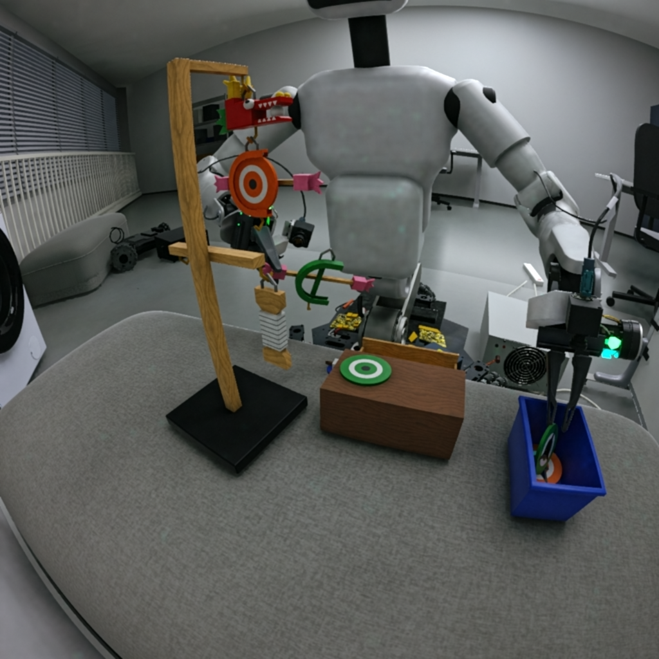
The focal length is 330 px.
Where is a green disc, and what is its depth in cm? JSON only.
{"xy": [354, 372], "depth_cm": 35.2}
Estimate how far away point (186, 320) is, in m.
0.655
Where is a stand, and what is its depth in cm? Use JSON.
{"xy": [260, 406], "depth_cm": 37.5}
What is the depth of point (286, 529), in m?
0.262
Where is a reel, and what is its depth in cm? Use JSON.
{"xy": [272, 340], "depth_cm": 30.4}
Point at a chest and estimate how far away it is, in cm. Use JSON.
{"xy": [364, 414], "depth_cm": 32.8}
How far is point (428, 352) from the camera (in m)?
0.431
